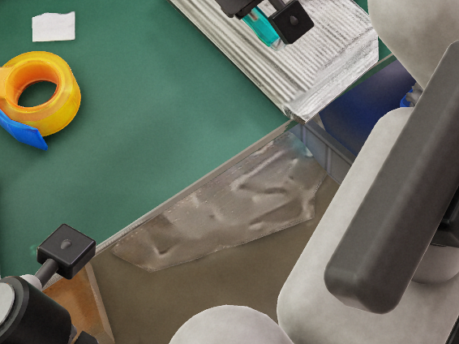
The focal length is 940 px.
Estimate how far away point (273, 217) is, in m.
1.941
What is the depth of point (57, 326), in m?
0.725
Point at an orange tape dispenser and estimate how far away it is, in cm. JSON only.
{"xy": [6, 109], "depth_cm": 122.9}
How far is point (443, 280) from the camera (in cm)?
63.0
